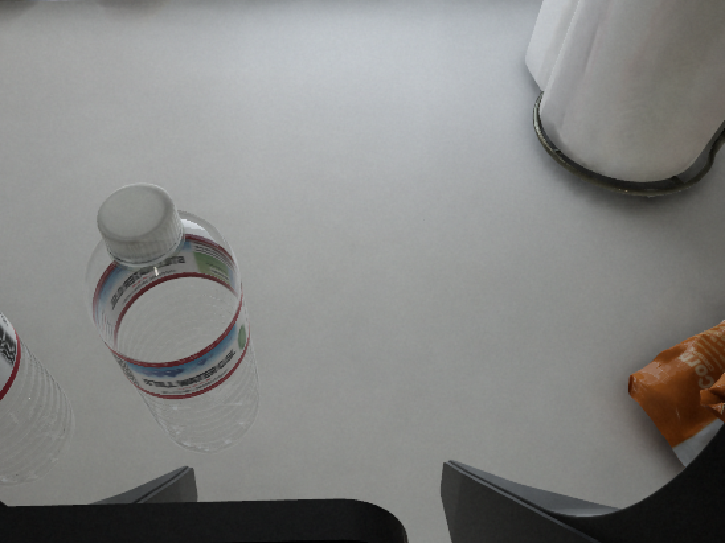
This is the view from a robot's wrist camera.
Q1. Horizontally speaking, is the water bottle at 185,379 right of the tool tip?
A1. No

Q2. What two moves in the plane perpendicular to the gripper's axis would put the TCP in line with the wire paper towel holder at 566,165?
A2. 20.0 cm to the right, 5.5 cm down

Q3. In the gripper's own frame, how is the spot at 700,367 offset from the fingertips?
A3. 22.7 cm to the right, 11.2 cm down, 16.6 cm forward

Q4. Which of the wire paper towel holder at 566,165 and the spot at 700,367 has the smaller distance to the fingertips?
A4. The spot at 700,367

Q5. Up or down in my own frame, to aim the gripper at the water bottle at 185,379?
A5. Down

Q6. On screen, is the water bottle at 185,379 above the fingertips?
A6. Yes

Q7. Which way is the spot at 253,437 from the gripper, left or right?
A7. Left

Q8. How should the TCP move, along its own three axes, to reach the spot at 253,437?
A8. 3.1 cm to the left, 15.6 cm down, 15.7 cm forward

